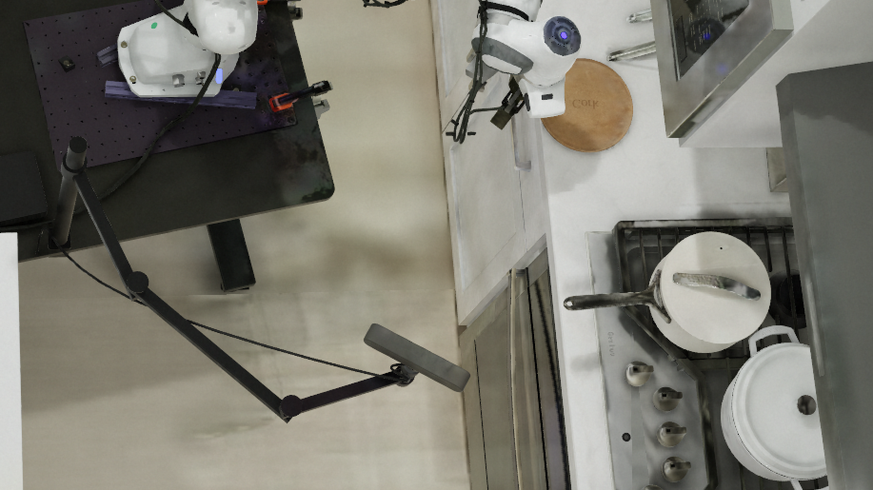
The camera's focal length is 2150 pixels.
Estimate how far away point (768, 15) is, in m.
3.027
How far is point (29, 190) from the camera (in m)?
3.867
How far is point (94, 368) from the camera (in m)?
4.575
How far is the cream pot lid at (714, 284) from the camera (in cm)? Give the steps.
Physical size ≈ 20.3 cm
Edge pixels: (690, 236), (742, 339)
Size in the image = √((742 − 690)² + (339 − 236)²) = 115 px
Distance from the camera = focal length × physical size ÷ size in the image = 2150 × 20.3 ÷ 115 = 379.5 cm
